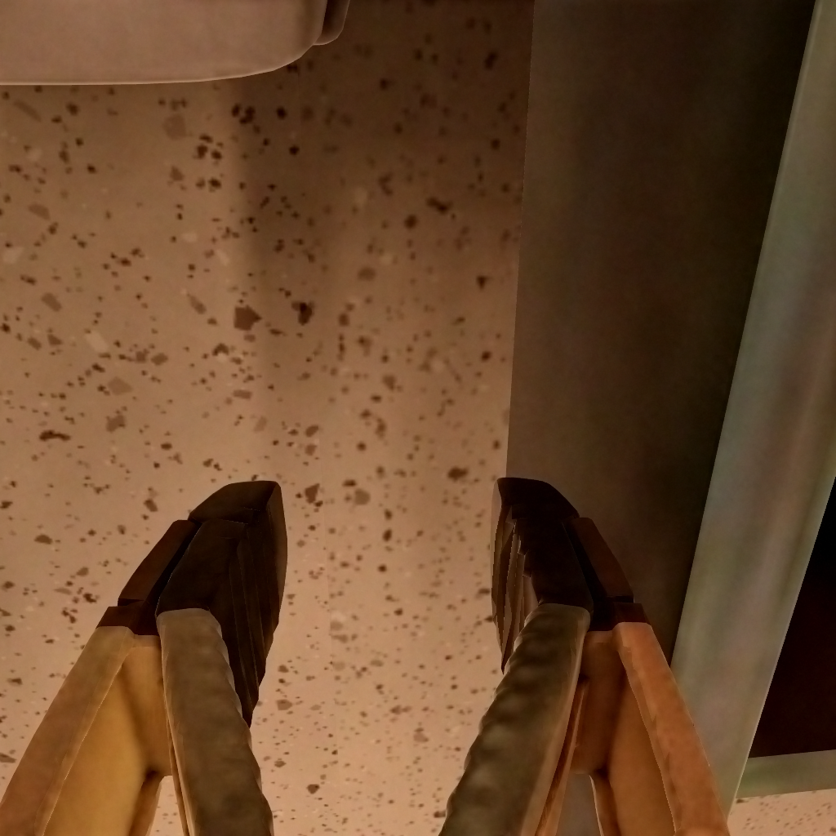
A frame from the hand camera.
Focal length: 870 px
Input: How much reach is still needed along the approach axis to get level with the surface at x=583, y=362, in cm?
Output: 3.5 centimeters.
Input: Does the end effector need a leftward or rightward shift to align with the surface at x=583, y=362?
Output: Right.
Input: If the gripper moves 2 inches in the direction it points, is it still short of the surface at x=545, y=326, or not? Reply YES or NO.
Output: YES.
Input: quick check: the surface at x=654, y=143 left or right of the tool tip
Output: Right.
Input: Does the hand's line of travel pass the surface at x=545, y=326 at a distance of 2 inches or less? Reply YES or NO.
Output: YES.
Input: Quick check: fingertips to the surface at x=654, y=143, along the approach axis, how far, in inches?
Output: 0.4 inches.
